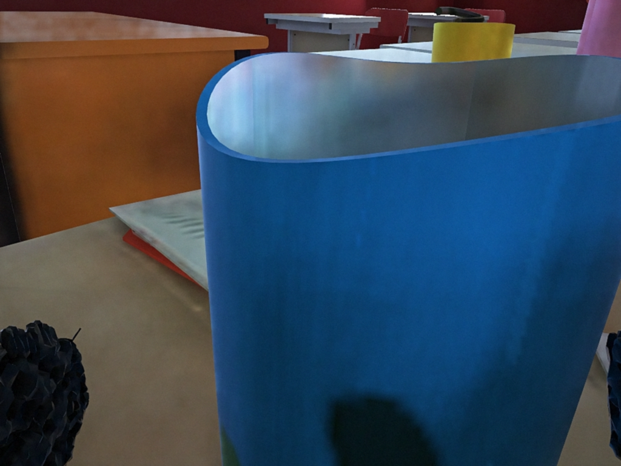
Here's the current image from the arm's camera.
Along the camera's viewing axis, the spot at column 446, row 384 is 6 cm out.
The camera sees the spot at column 175, row 250 at a depth of 25 cm.
The distance between the camera and the spot at column 483, row 336 comes out to 6 cm.
The depth of the spot at column 283, row 249 is 6 cm.
